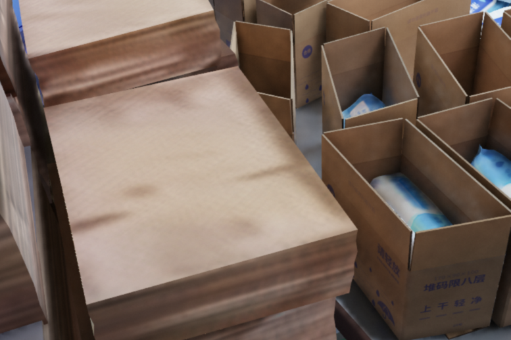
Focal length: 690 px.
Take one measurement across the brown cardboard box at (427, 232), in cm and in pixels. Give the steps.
Real size ≈ 22.8 cm
Endpoints: (392, 119), (460, 335)
Size in pixels = √((460 - 392)² + (335 - 119)²) = 226 px
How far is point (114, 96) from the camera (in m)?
0.672
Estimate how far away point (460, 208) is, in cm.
66.3
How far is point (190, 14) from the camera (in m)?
0.669
